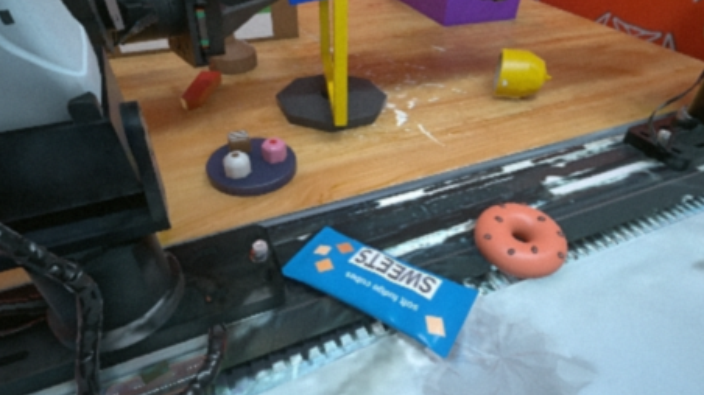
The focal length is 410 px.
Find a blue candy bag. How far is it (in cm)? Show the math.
Position in the image: (387, 283)
Opposite edges: (305, 246), (462, 324)
Apparent size = sqrt((462 - 305)^2 + (324 - 246)^2) = 175 px
Real size ≈ 12.6 cm
Depth = focal length * real size / apparent size = 410 * 12.6 / 175 = 29.5 cm
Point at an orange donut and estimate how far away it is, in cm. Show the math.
Position in the image: (530, 260)
Opposite edges: (475, 240), (565, 240)
Apparent size = 565 - 475 = 90 px
Real size ≈ 6.6 cm
Depth = focal length * real size / apparent size = 410 * 6.6 / 90 = 30.1 cm
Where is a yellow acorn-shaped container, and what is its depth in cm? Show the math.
Position in the image: (527, 80)
Opposite edges: (495, 71), (551, 78)
Apparent size = sqrt((551 - 495)^2 + (78 - 71)^2) = 56 px
Real size ≈ 7.0 cm
Depth = focal length * real size / apparent size = 410 * 7.0 / 56 = 51.2 cm
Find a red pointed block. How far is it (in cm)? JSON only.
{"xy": [207, 80], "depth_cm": 51.8}
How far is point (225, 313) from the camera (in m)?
0.260
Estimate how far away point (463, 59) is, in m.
0.636
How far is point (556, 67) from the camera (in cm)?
62.3
